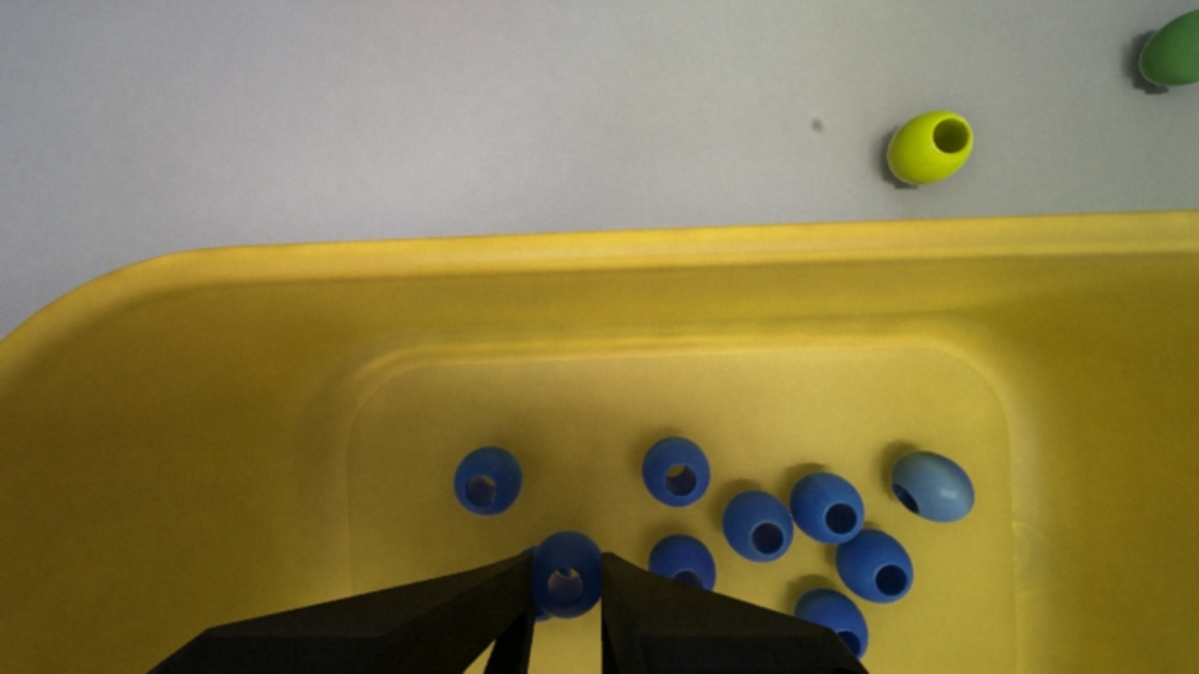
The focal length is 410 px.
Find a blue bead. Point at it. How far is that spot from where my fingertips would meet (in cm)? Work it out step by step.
Where the fingertips would meet: pixel (569, 578), depth ~ 10.5 cm
Blue bead: pixel (756, 523), depth ~ 10.8 cm
Ahead = object depth - fingertip depth = 10.8 - 10.5 = 0.3 cm
Right of the fingertips ~ 4.9 cm
Down from the fingertips ~ -1.3 cm
Straight-line distance = sqrt(ahead**2 + right**2 + down**2) = sqrt(0.3**2 + 4.9**2 + (-1.3)**2) = 5.1 cm
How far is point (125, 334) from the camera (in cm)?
6.2
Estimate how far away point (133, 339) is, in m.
0.06
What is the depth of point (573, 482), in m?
0.12
